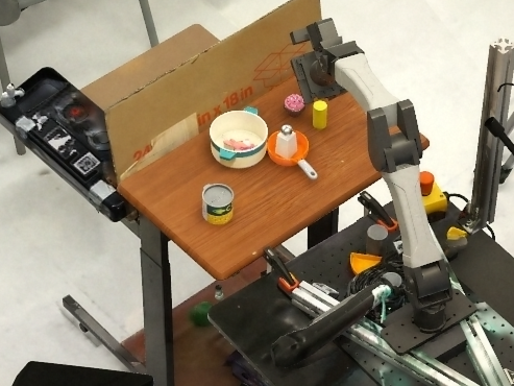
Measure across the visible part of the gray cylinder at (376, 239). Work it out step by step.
Actual size ~ 6.8 cm
Opposite edges: (375, 256), (378, 224)
Size in the image = sqrt((378 - 375)**2 + (256 - 224)**2) = 32 px
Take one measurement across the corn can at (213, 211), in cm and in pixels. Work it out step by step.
Actual size ~ 6.3 cm
Opposite edges: (202, 211), (232, 211)
Size in the image = 232 - 202 = 30 px
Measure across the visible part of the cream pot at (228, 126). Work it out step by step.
Actual size ~ 12.6 cm
Opposite edges: (211, 147), (267, 131)
Size in the image = sqrt((267 - 211)**2 + (147 - 131)**2) = 58 px
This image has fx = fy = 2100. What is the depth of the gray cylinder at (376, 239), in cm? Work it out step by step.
Distance from the camera = focal length * actual size / size in the image = 2100 * 6.8 / 32 = 446.2 cm
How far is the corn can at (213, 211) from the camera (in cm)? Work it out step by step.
Distance from the camera = focal length * actual size / size in the image = 2100 * 6.3 / 30 = 441.0 cm
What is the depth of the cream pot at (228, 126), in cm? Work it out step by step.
Distance from the camera = focal length * actual size / size in the image = 2100 * 12.6 / 58 = 456.2 cm
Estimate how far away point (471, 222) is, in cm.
443.3
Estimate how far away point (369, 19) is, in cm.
595.2
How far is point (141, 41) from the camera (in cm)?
589.9
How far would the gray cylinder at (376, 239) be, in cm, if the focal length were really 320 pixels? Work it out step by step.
Distance from the camera = focal length * actual size / size in the image = 320 * 6.8 / 32 = 68.0 cm
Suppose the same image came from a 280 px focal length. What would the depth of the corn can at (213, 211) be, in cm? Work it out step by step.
Distance from the camera = focal length * actual size / size in the image = 280 * 6.3 / 30 = 58.8 cm
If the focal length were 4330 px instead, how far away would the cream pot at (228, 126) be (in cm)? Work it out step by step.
Distance from the camera = focal length * actual size / size in the image = 4330 * 12.6 / 58 = 940.7 cm
